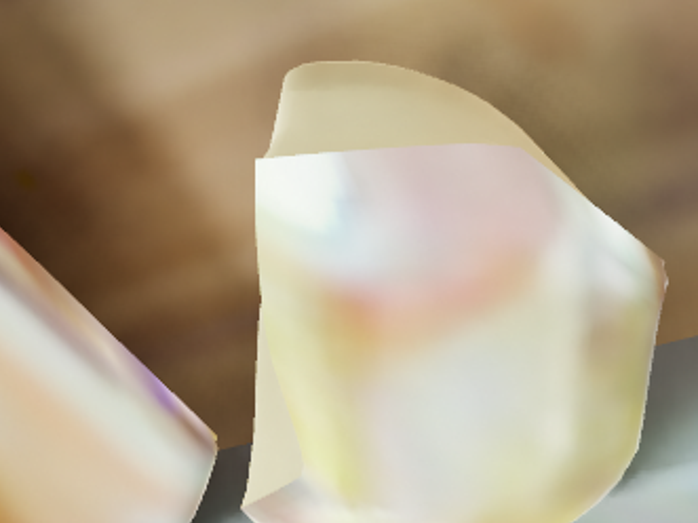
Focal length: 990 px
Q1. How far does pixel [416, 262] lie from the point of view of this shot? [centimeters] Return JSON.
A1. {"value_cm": 8.9}

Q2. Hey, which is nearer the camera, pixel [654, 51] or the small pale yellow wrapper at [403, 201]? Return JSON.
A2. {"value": "small pale yellow wrapper at [403, 201]"}

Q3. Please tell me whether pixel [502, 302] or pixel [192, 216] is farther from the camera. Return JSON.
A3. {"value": "pixel [192, 216]"}

